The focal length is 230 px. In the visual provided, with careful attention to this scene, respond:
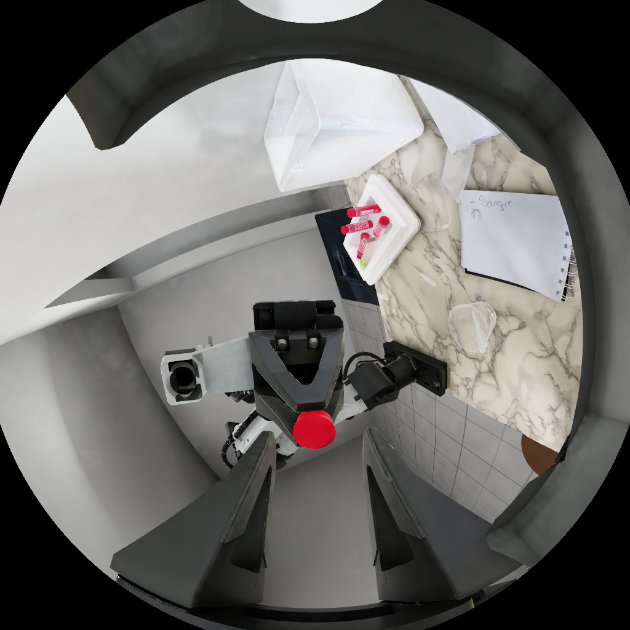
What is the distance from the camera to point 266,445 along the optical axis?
0.247 ft

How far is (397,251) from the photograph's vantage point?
1.289 ft

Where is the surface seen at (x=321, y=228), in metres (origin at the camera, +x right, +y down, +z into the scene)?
(0.026, -0.350, 0.885)

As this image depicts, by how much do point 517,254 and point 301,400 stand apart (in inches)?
10.72

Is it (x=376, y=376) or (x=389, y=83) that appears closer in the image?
(x=389, y=83)

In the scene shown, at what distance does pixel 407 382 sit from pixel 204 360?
0.410 m

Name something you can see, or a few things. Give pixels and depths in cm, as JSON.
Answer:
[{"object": "red vial cap", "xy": [307, 432], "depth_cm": 8.8}, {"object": "white spiral notebook", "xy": [536, 248], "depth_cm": 15.6}, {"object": "white open-top container", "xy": [352, 130], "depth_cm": 20.2}, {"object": "clear plastic sleeve", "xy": [450, 178], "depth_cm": 23.1}]

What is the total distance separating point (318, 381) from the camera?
0.110 m

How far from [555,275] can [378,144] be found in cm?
28.0

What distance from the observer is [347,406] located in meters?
0.399

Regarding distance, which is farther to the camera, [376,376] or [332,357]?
[376,376]

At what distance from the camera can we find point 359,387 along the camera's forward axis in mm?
409

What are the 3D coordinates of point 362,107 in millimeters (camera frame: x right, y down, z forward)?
(56, -242, 187)

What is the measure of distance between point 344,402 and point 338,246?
59.7 cm

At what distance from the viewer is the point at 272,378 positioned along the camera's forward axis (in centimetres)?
11.7

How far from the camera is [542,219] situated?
0.136m

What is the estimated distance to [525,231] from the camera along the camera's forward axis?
0.162m

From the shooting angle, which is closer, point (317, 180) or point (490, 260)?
point (490, 260)
